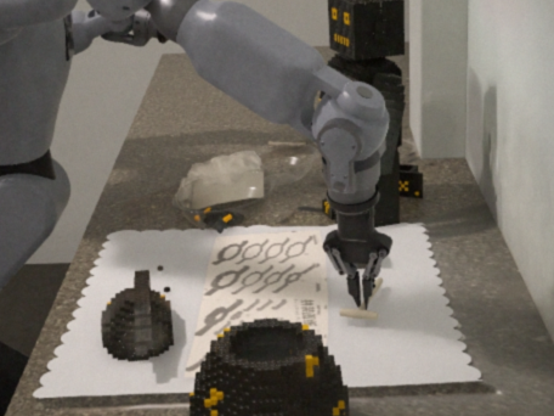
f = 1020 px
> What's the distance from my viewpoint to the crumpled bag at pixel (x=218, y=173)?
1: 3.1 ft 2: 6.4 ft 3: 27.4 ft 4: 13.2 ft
2: 6.4 ft
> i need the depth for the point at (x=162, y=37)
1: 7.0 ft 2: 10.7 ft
1: 7.0 ft
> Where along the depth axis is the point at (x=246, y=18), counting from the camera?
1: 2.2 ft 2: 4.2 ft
2: 4.2 ft
